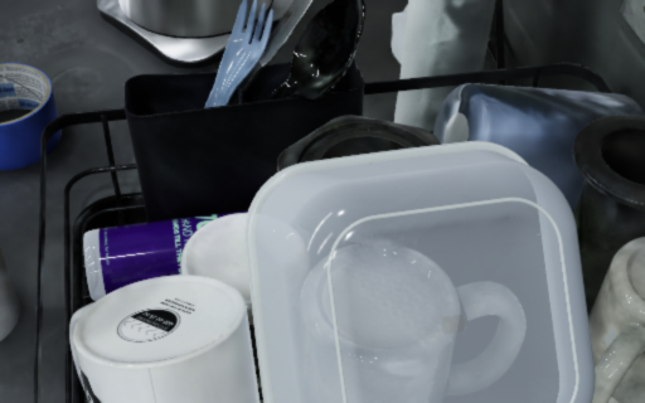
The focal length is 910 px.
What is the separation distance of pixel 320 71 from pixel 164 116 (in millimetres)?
103

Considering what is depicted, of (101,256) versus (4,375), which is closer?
(101,256)

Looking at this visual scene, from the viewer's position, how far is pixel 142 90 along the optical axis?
0.607 m

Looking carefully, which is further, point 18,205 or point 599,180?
point 18,205

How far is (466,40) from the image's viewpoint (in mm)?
706

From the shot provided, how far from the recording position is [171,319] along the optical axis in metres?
0.451

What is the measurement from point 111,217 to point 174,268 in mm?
119

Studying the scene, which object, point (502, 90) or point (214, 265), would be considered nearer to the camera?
point (214, 265)

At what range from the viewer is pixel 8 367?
0.618 metres

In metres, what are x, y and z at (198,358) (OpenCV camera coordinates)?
(-0.057, 0.072, 0.419)

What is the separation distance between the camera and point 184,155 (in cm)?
58.2

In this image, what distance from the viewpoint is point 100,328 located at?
449 millimetres

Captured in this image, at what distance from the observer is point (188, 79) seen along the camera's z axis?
610 mm

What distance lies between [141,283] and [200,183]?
0.126 meters

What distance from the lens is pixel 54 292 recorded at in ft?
2.179

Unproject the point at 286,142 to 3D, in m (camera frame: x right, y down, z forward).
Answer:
(-0.023, -0.038, 0.592)

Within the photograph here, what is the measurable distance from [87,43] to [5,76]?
119mm
